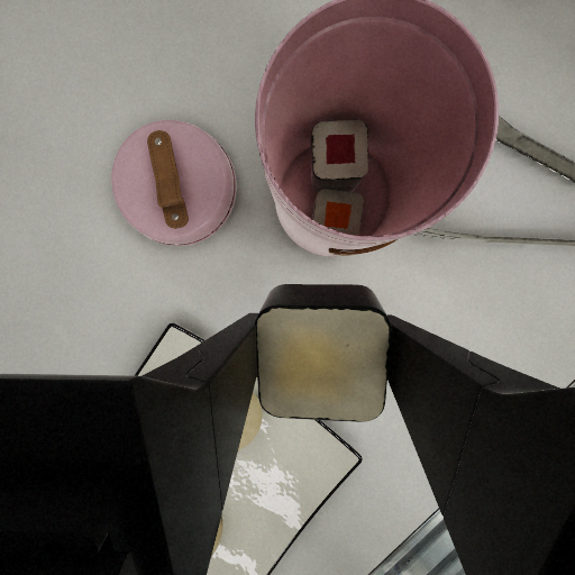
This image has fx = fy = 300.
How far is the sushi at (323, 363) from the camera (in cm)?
10.0
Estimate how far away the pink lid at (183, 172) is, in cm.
26.2
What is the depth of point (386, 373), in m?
0.094
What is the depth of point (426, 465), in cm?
7.7
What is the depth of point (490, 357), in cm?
29.0
